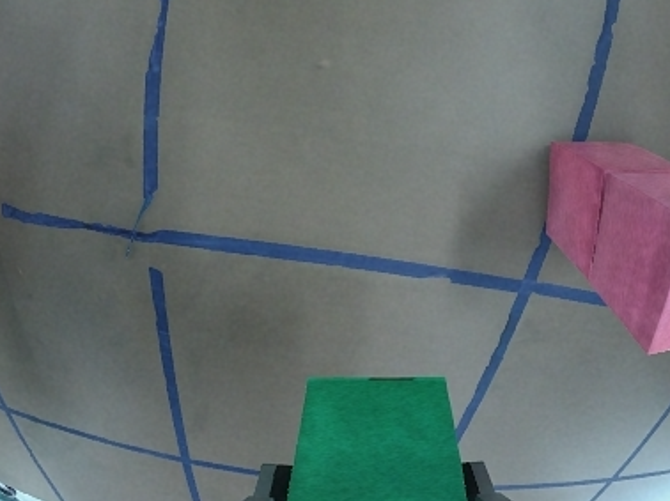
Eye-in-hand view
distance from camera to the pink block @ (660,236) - 120 mm
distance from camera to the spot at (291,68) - 201 mm
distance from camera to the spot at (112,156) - 223 mm
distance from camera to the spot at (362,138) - 216 mm
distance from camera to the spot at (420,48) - 193 mm
